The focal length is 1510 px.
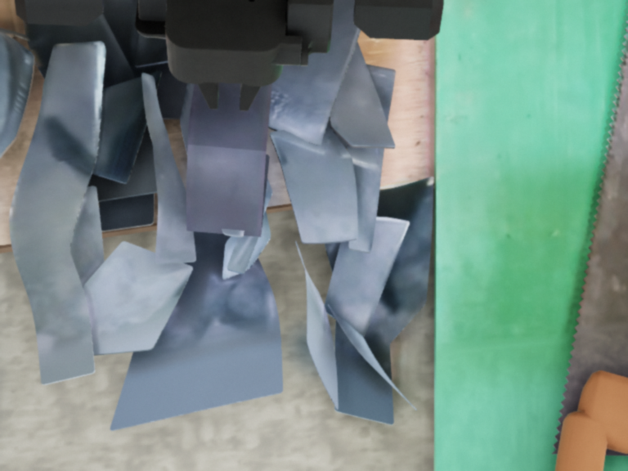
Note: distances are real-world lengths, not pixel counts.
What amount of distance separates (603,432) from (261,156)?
229mm

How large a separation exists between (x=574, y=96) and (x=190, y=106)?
8.97 inches

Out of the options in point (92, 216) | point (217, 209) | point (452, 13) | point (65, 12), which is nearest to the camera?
point (65, 12)

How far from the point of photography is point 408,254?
83.9 cm

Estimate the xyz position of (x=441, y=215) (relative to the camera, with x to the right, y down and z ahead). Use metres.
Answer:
(0.071, -0.011, 0.839)

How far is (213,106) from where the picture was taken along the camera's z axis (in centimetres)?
73.1

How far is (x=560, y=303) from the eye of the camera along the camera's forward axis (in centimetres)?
82.7

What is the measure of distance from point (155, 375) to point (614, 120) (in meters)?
0.297

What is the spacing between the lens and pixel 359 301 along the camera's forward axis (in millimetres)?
832

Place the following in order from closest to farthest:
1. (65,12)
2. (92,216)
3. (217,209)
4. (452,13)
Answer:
1. (65,12)
2. (217,209)
3. (92,216)
4. (452,13)

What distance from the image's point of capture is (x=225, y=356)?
78.5 centimetres

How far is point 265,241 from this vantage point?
79.2 cm

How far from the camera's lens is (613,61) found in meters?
0.872

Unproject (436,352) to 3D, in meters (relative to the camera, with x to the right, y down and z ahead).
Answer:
(0.066, 0.063, 0.816)

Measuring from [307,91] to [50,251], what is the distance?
0.161 meters

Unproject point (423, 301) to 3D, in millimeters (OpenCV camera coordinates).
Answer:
(61, 36, 832)

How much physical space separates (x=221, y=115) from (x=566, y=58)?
0.228 m

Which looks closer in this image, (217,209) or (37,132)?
(217,209)

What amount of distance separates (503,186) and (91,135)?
0.230m

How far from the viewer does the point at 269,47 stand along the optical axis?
0.599m

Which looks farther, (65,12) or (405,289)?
(405,289)

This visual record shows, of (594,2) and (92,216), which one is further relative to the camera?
(594,2)

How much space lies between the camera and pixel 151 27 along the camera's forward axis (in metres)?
0.667
